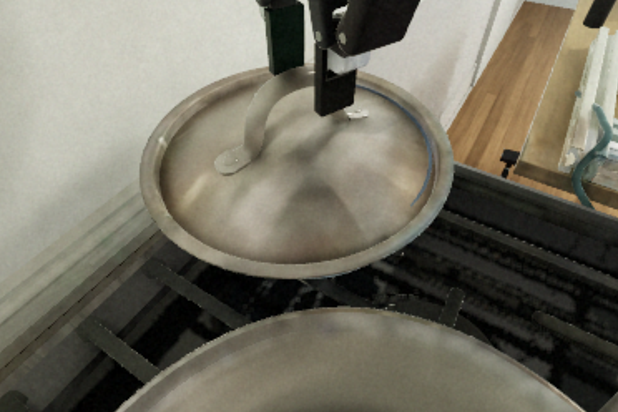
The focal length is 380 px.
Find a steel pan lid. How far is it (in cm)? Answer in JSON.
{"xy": [259, 165], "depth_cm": 22.3}
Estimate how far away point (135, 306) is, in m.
0.251
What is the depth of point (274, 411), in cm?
17.7
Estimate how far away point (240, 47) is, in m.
0.400
